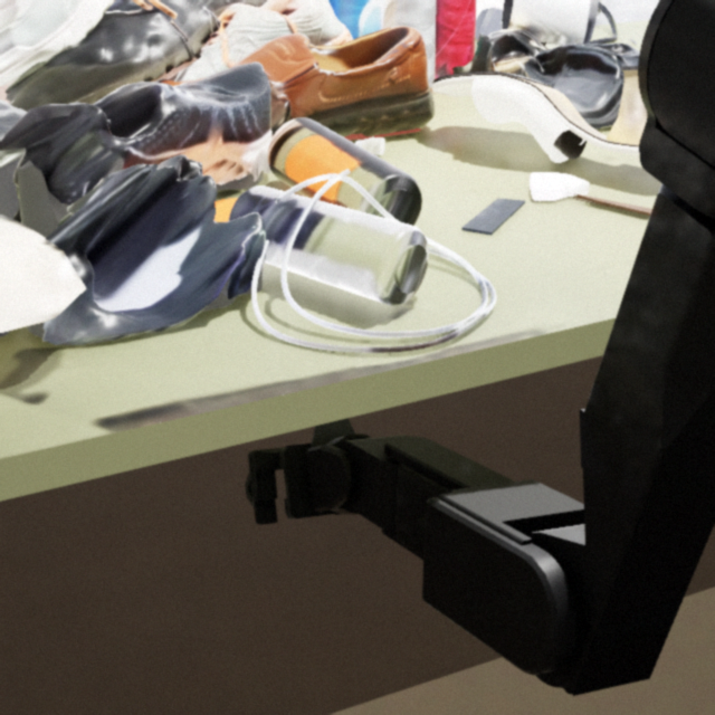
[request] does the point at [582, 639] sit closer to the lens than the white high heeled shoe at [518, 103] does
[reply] yes
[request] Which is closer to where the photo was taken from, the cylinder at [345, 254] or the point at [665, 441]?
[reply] the point at [665, 441]
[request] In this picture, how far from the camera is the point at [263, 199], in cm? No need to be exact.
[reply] around 105 cm
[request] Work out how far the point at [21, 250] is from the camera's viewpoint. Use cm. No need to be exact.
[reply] around 94 cm
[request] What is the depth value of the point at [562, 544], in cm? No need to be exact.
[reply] around 85 cm
